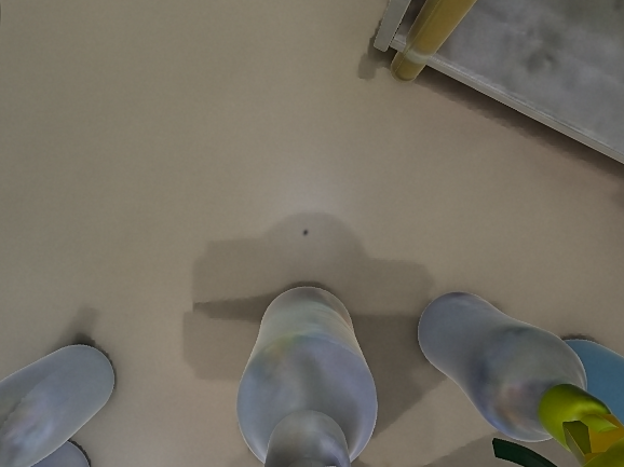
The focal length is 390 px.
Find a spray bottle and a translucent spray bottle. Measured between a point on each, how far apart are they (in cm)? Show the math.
Spray bottle: pixel (64, 402), depth ≈ 29.3 cm
Translucent spray bottle: pixel (452, 324), depth ≈ 31.4 cm
Gap in the image plane ≈ 30.6 cm
Depth gap = 31.4 − 29.3 = 2.1 cm
Total distance = √(gap in the image plane² + depth gap²) = √(30.6² + 2.1²) = 30.7 cm
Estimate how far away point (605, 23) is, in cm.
30.9
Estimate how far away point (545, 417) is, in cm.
21.3
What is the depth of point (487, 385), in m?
0.245
